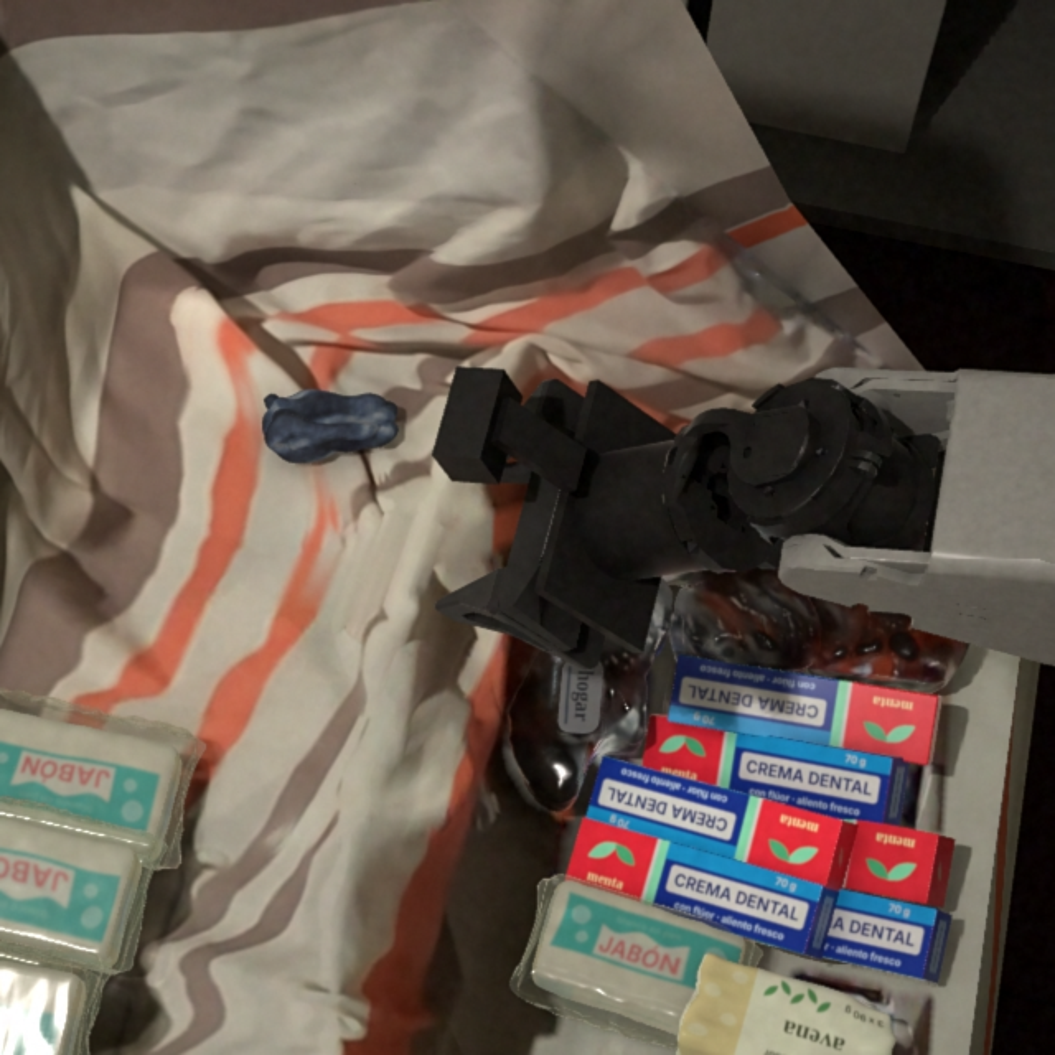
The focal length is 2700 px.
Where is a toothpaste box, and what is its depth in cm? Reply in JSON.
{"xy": [904, 853], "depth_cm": 140.9}
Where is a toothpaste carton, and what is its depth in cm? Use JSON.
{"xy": [640, 866], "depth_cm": 143.7}
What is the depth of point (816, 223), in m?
2.229
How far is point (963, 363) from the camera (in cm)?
227.2
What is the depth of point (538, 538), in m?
1.164
